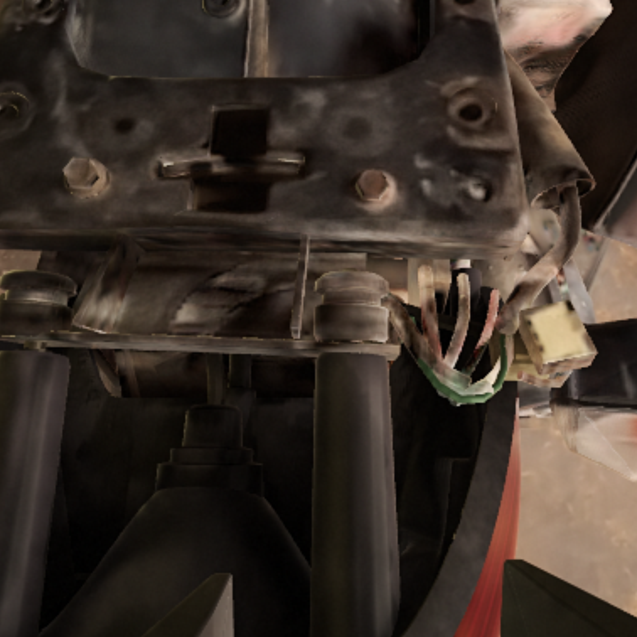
* **the spot at (398, 196) depth value (inches):** 6.6
* **camera range to the spot at (356, 103) (inches):** 7.3
* **the spot at (256, 310) depth value (inches):** 6.8
* **depth of the spot at (48, 326) (inches):** 5.9
* **line length the spot at (48, 326) to the spot at (356, 103) (inches):** 4.7
